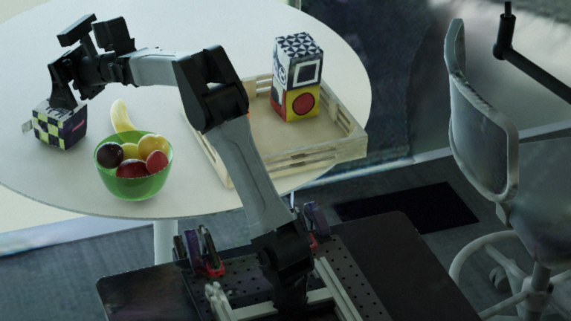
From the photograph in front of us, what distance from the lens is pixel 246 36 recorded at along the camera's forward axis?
2.715 meters

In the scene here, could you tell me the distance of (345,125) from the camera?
241.4 centimetres

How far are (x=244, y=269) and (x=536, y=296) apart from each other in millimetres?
1357

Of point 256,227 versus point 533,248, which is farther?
point 533,248

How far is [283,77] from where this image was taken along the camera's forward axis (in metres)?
2.374

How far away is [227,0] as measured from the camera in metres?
2.850

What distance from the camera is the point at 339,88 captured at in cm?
255.3

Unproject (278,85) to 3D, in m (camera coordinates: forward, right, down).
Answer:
(2.412, -0.015, -0.156)

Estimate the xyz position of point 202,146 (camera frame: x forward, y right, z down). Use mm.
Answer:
(2355, -168, -28)

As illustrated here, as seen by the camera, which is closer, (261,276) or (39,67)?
(261,276)

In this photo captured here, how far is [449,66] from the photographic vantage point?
2.637 m

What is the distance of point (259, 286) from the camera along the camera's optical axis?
6.708 ft

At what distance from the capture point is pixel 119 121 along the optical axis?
2.359 m

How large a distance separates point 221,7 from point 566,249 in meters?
1.036

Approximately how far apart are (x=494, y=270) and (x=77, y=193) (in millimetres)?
1748

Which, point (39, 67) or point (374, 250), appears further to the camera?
point (39, 67)

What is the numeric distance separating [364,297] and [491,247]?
4.591 feet
